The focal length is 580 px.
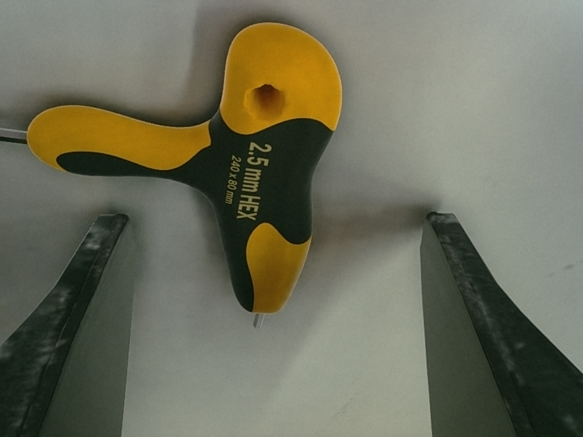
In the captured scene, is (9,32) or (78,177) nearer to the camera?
(9,32)

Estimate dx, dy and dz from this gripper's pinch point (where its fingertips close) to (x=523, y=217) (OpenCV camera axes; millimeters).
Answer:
(60, -9, 1)

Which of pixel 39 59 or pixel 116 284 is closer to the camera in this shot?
pixel 39 59

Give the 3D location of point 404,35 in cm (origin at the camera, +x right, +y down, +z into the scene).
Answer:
(2.0, -3.3, 10.3)

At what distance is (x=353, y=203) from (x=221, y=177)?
39 millimetres

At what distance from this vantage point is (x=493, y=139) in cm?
12.3

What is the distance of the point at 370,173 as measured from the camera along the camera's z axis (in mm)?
129

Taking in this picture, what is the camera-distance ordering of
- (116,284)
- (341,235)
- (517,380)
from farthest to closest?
1. (341,235)
2. (116,284)
3. (517,380)

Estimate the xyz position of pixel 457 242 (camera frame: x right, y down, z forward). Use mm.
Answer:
(35, 5, 124)

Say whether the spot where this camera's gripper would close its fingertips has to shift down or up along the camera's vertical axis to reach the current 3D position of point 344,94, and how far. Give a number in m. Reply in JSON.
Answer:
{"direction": "up", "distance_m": 0.033}

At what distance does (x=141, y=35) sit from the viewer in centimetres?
10.1

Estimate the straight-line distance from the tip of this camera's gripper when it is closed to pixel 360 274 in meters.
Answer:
0.028

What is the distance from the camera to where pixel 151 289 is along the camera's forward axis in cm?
15.8

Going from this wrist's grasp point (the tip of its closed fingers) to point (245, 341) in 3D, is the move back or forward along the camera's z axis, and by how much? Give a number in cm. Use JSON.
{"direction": "forward", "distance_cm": 3.9}

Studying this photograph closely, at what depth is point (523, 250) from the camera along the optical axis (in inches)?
5.96

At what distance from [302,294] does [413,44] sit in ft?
0.263

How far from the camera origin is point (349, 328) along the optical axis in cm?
17.7

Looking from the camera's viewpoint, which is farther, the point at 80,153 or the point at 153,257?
the point at 153,257

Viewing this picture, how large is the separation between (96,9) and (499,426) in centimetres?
9.6

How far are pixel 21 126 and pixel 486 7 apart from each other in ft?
0.296

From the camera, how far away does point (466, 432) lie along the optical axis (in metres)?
0.111

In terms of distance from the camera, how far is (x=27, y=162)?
4.79 inches

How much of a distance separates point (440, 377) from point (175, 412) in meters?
0.124

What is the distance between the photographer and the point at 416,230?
14.4 cm

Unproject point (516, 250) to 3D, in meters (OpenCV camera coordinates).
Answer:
(0.058, 0.008, 0.152)

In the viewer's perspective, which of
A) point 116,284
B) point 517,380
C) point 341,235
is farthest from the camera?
point 341,235
